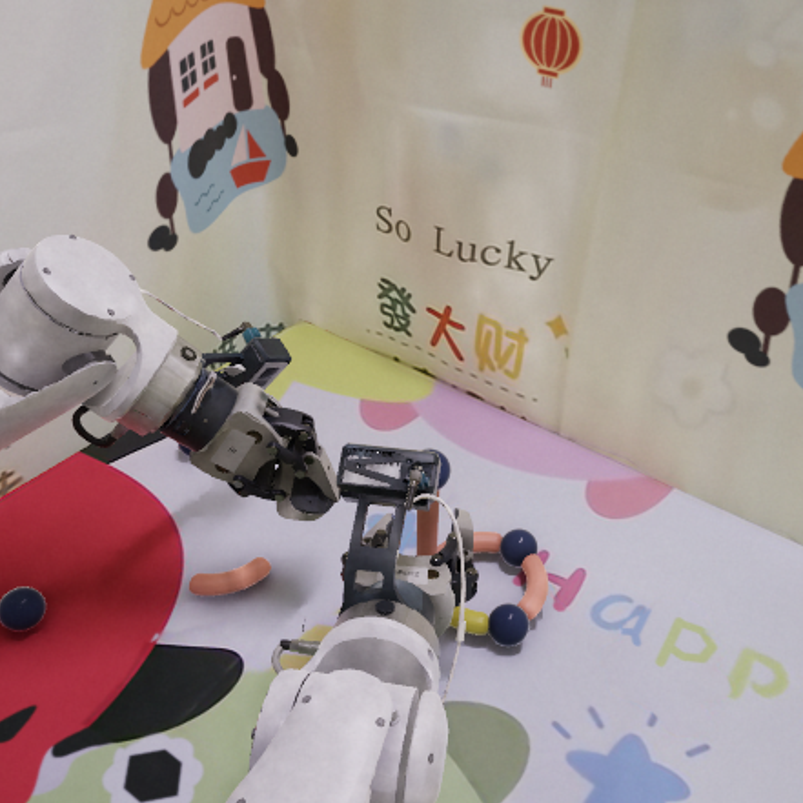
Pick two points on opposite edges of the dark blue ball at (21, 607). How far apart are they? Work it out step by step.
Real span ≈ 3.5 cm
Opposite edges: (21, 586), (21, 631)
Apparent span = 631 - 586 = 45 px
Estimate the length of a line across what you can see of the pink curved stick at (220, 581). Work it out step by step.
Real span ≈ 7.0 cm
Opposite edges: (189, 590), (270, 568)
Apparent span = sqrt((270 - 189)^2 + (590 - 568)^2) = 84 px
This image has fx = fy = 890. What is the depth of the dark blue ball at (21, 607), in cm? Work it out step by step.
Depth = focal length * real span / apparent span = 890 * 3.5 / 45 = 69.2 cm
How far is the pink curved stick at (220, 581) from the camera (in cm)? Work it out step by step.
Depth = focal length * real span / apparent span = 890 * 7.0 / 84 = 74.2 cm
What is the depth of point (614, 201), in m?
0.853
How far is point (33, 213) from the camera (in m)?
0.824
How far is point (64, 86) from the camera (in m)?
0.790
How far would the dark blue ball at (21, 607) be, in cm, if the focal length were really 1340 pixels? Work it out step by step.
Depth = focal length * real span / apparent span = 1340 * 3.5 / 45 = 104.2 cm
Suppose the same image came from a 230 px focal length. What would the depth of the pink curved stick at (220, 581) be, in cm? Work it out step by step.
Depth = focal length * real span / apparent span = 230 * 7.0 / 84 = 19.2 cm
